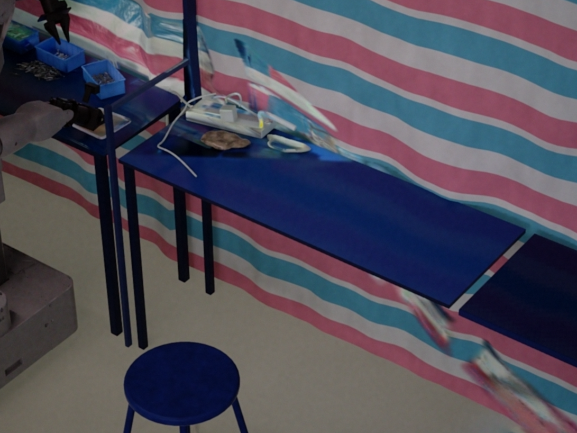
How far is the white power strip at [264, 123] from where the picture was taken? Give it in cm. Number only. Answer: 448
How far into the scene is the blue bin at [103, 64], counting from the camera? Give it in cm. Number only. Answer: 476
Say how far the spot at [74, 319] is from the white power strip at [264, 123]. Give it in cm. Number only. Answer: 92
